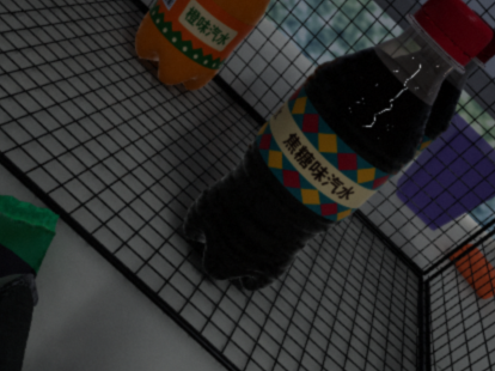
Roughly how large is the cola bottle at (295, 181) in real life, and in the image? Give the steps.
Actual span ~ 13.6 cm
Opposite edges: (205, 272), (435, 41)
Span in pixels = sqrt((435 - 205)**2 + (272 - 41)**2) = 326 px
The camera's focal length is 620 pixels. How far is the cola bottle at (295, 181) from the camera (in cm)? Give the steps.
Depth = focal length * actual span / span in pixels = 620 * 13.6 / 326 = 25.9 cm
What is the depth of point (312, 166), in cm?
25.3
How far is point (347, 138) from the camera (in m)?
0.244
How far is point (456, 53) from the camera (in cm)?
23.4
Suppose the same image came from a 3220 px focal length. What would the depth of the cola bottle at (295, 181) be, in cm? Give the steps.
Depth = focal length * actual span / span in pixels = 3220 * 13.6 / 326 = 134.3 cm
